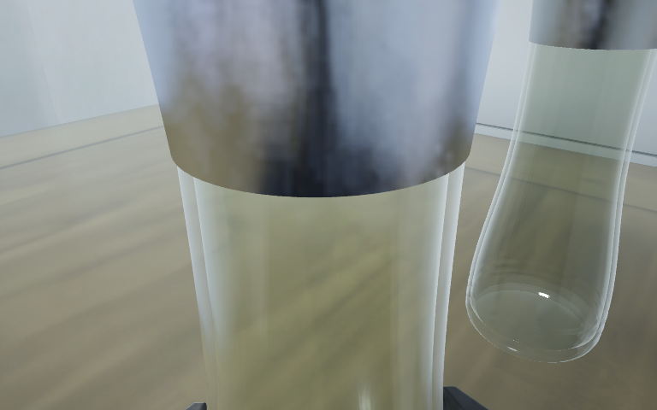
Q1. From where the camera stands, is point (609, 11) or the glass container at (564, 312) closer?
A1. Point (609, 11)

Q2. Not the pixel distance, the real one: how far is the glass container at (564, 312) from point (609, 11)? A rough figure will do.
A2. ~4 in

Q3. distance from camera to point (361, 180)? A rough figure will do.
A3. ~2 in

Q4. Measure the straight-line distance from point (218, 129) to point (446, 106). A rough figure will do.
A4. ~1 in

Q5. Can you estimate how far point (631, 2) is from point (361, 180)? A rough figure will do.
A5. ~5 in

Q6. How much farther than point (218, 129) is point (575, 48) from the camera? A rough figure will do.
A6. ~4 in

Q7. In this picture, how far from the camera is point (446, 106)? A rough figure will do.
A7. ~2 in

